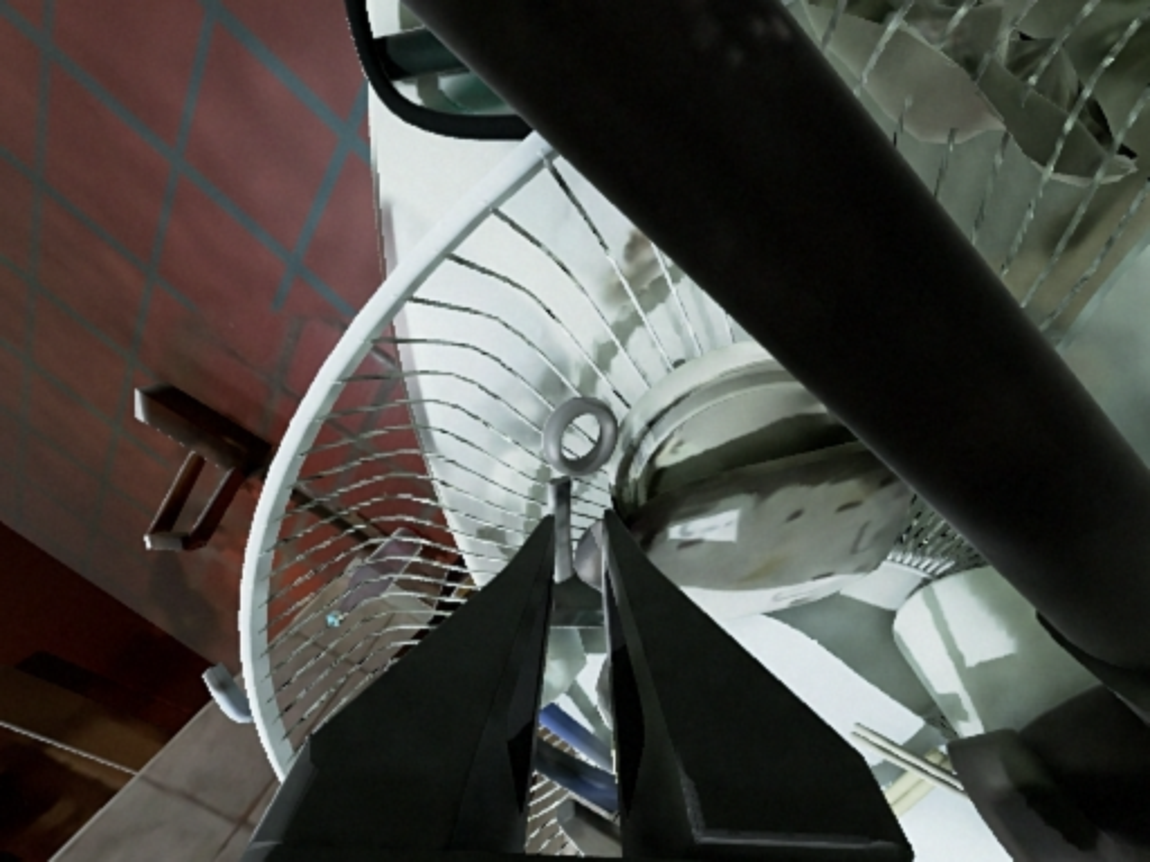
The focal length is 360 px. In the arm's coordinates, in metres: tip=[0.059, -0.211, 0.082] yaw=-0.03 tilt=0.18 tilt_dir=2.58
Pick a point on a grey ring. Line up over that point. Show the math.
Grey ring: pixel (585, 405)
Spot straight below the gripper: (597, 459)
Gap right in the image ≈ 0.001 m
Gap up in the image ≈ 0.039 m
Image right, in the arm's axes = (cos(yaw), sin(yaw)) = (cos(-0.03), sin(-0.03)) = (1.000, -0.030)
Image up, in the arm's axes = (-sin(yaw), cos(yaw)) = (0.030, 1.000)
Move = gap right × image right + gap up × image up = 0.001 × (1.000, -0.030) + 0.039 × (0.030, 1.000) = (0.002, 0.039) m
New position = tip + move = (0.059, -0.211) + (0.002, 0.039) = (0.061, -0.172) m
Distance to move = √(0.002² + 0.039²) = 0.039 m
Lined up already (within 0.02 m)? 0.039 ≥ 0.02, so no
